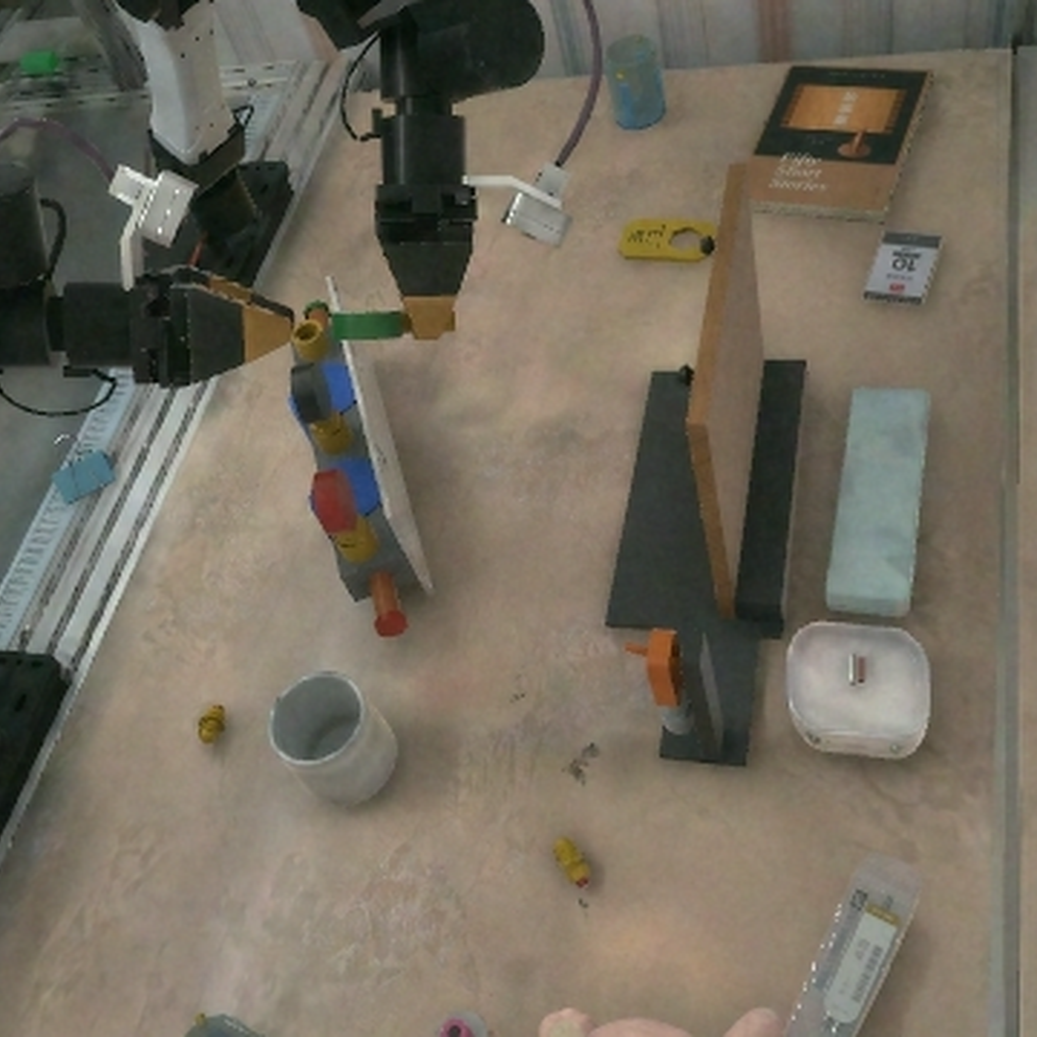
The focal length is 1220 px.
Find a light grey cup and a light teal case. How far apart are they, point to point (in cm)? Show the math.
Light grey cup: pixel (364, 753), depth: about 84.8 cm
Light teal case: pixel (874, 551), depth: about 87.3 cm
Difference across the image: about 38.9 cm
Depth difference = 87.3 - 84.8 = 2.5 cm
Straight-line distance = sqrt(difference across the image^2 + depth difference^2) = sqrt(38.9^2 + 2.5^2) = 39.0 cm
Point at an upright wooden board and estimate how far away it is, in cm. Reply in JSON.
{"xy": [733, 462], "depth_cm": 83.1}
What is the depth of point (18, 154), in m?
1.516
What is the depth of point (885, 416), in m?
0.938
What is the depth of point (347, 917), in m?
0.839
